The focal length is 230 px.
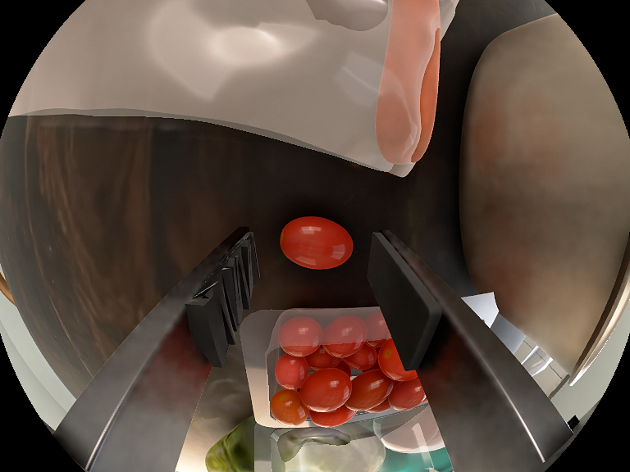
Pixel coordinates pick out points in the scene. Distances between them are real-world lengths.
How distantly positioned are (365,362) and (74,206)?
0.20 meters

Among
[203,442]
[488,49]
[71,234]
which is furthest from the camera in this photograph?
[203,442]

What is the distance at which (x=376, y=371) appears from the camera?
4.34 inches

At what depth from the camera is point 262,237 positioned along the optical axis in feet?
0.35

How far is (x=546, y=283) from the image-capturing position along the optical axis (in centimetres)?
5.4

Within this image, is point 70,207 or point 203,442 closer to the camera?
point 70,207

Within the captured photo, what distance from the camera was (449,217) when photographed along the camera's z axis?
0.385ft

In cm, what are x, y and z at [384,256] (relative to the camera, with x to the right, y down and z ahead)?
(2.1, 0.6, 6.7)

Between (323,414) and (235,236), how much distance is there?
11.4 cm

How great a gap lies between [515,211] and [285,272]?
0.364 ft

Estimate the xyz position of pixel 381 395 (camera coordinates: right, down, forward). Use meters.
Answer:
(0.036, 0.087, 0.099)

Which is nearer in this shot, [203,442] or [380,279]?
[380,279]

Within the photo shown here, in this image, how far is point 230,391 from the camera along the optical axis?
0.478 ft

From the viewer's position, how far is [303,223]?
0.09 m

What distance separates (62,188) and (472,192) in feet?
0.78

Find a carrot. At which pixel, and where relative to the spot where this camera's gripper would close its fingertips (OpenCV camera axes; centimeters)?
[430, 107], offset (4.3, -5.5, -1.7)

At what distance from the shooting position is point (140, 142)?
0.08 meters

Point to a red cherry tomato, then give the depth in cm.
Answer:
(322, 397), 9.3 cm

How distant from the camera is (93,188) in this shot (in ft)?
0.27
